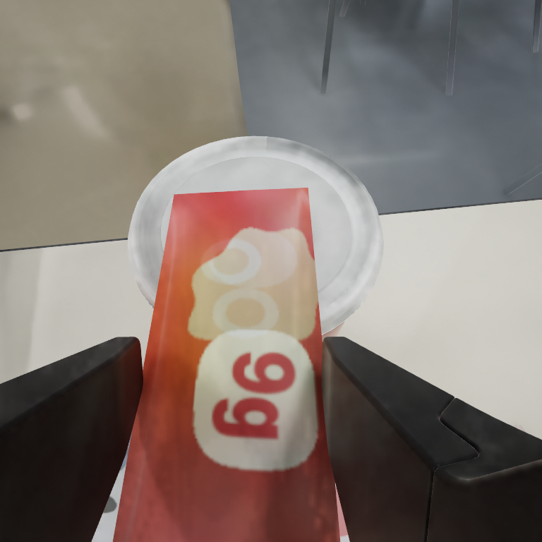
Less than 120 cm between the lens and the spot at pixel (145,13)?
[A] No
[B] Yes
B

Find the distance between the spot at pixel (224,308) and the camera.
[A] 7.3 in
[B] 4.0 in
B

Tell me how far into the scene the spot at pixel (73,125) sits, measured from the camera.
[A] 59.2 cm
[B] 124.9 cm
A

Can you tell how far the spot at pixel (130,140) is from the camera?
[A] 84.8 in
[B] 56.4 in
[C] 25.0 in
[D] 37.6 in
C

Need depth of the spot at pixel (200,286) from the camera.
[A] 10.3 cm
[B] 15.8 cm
A

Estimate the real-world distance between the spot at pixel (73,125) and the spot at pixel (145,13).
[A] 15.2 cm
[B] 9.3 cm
A

